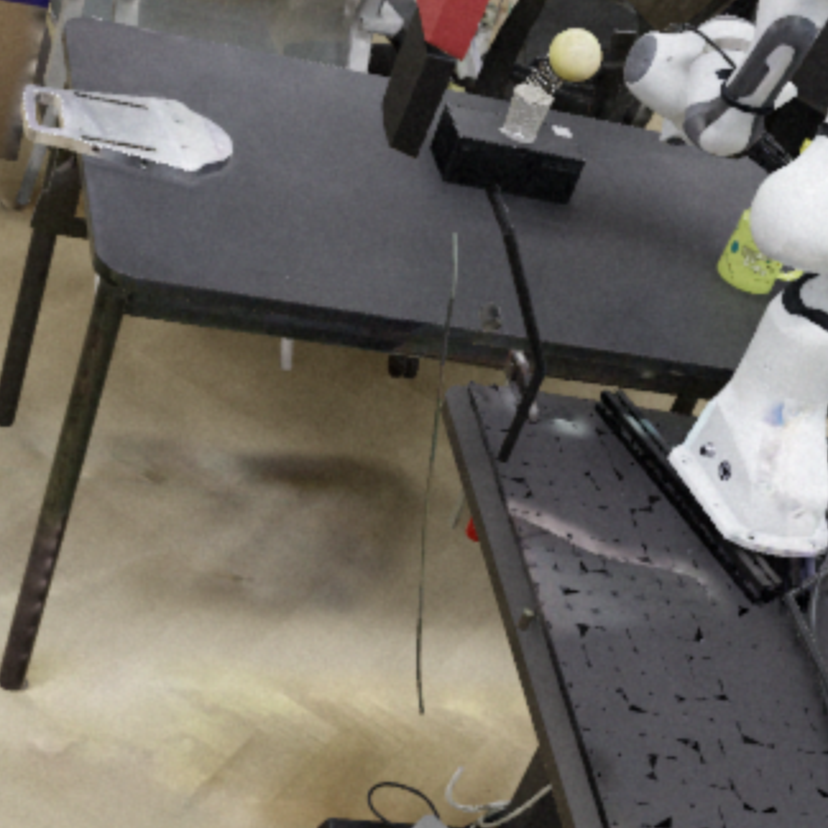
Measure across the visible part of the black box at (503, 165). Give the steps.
Physical span ≈ 21.9 cm
Edges: (434, 137), (572, 194)
Apparent span = √((572 − 434)² + (194 − 137)²) = 149 px
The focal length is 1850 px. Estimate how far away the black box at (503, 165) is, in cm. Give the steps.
Distance from the camera = focal length × physical span / apparent span = 1850 × 21.9 / 149 = 271.9 cm
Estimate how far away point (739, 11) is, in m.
4.045
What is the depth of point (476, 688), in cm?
299.6
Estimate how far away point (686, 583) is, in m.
2.048
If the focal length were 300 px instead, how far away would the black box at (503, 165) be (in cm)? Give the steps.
Distance from the camera = focal length × physical span / apparent span = 300 × 21.9 / 149 = 44.1 cm
